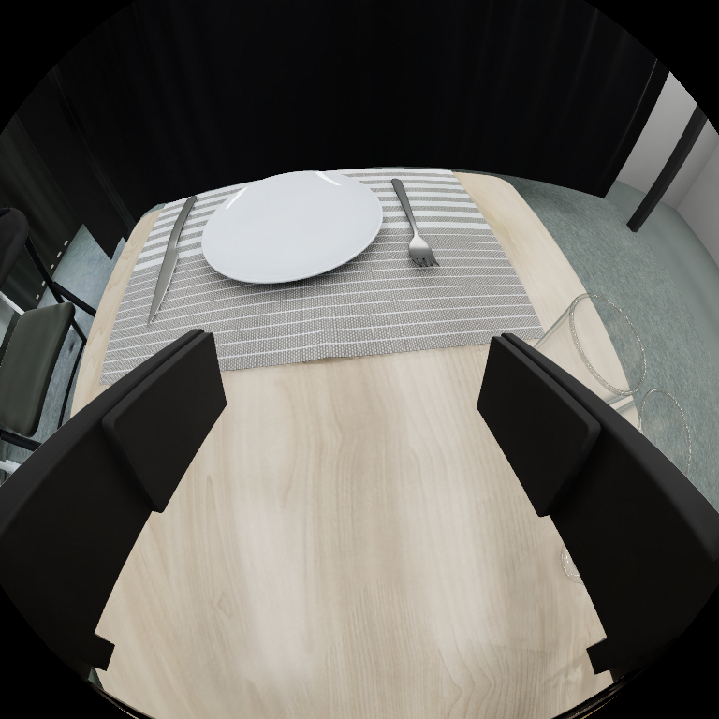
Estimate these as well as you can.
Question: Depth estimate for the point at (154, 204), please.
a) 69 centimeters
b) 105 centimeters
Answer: b

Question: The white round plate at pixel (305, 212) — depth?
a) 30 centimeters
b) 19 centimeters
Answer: a

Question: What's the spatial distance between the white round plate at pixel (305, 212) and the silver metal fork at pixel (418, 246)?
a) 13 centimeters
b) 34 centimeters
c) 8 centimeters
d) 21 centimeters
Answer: a

